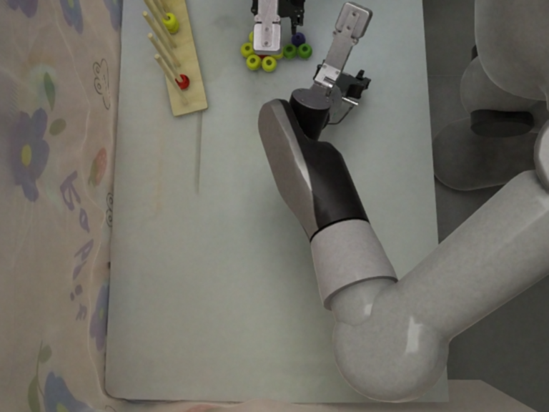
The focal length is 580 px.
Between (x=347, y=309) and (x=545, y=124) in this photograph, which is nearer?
(x=545, y=124)

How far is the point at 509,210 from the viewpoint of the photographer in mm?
589

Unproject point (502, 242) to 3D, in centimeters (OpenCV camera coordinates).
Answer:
(22.9, 3.6, 58.5)

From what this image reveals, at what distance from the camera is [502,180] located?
1.345 meters

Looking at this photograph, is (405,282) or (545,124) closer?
(545,124)

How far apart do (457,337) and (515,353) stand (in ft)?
0.559

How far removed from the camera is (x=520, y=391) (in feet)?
5.513

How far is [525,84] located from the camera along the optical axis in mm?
667

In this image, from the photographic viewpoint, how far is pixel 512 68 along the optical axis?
0.657m

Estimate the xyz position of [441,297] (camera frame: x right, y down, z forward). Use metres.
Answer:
(0.174, 0.096, 0.609)

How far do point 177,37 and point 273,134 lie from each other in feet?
1.515

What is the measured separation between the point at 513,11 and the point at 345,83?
1.253ft

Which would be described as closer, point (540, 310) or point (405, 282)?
point (405, 282)

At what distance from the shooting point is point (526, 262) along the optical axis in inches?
22.91

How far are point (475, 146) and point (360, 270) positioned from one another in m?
0.797

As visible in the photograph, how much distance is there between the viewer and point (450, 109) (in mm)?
1550

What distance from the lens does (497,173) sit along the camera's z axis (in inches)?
52.20
